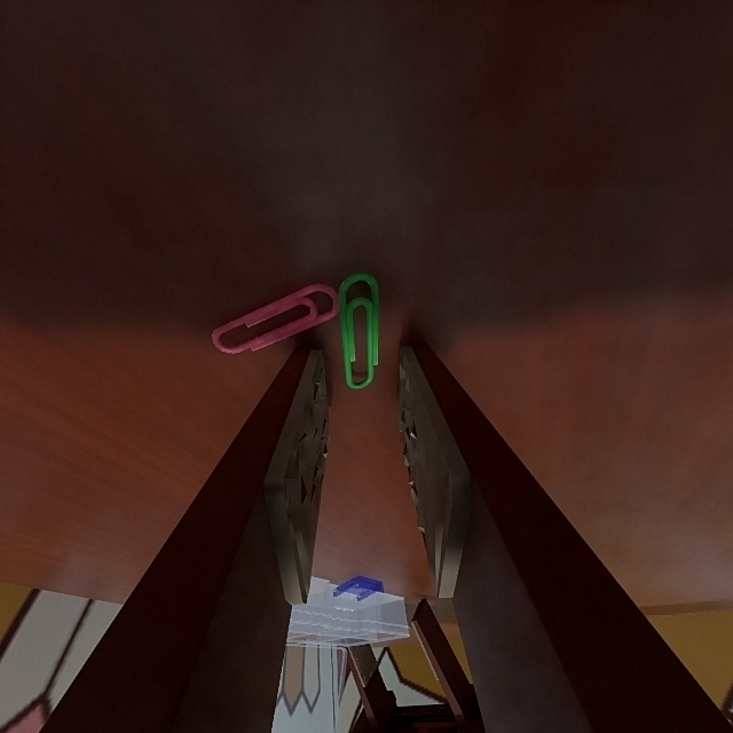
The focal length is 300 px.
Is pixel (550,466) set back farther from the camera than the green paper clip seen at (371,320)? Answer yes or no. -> yes
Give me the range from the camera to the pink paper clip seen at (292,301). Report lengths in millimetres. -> 56 mm
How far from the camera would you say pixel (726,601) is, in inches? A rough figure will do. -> 13 in
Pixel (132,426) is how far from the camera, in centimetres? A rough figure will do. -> 8 cm
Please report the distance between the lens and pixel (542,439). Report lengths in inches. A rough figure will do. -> 4 in
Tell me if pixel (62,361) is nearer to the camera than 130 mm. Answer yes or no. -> yes
